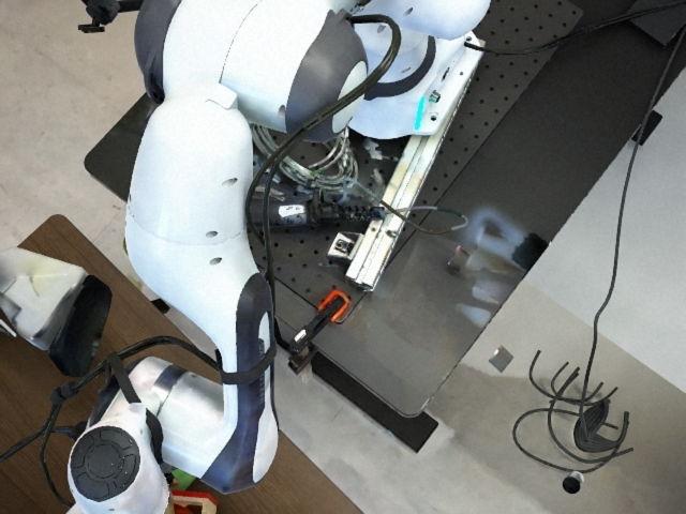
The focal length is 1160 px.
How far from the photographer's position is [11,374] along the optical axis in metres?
1.578

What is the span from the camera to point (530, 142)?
5.462 ft

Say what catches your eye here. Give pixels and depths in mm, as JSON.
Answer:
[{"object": "white angular block", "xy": [71, 319], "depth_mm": 1479}, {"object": "cable", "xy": [445, 209], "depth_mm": 1559}]

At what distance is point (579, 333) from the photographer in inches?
91.03

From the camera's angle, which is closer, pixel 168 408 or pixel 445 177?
pixel 168 408

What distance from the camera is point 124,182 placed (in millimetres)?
1657

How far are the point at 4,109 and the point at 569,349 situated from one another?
4.228 feet

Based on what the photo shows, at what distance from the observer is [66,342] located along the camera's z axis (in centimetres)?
147.4

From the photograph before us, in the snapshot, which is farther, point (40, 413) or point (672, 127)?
point (672, 127)

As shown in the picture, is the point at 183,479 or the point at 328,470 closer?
the point at 183,479

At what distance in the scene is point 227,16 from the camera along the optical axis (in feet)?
3.313

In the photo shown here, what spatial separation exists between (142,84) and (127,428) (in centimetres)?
149.2

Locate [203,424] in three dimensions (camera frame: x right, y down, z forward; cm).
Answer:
(-14.0, 16.8, 116.2)

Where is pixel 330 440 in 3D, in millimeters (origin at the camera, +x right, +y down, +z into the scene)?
(-24, 356, 2253)

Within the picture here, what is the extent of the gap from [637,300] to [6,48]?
1.444 m

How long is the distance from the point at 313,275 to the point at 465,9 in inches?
18.95

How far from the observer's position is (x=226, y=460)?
115.2 centimetres

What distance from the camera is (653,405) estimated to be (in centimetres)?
226.4
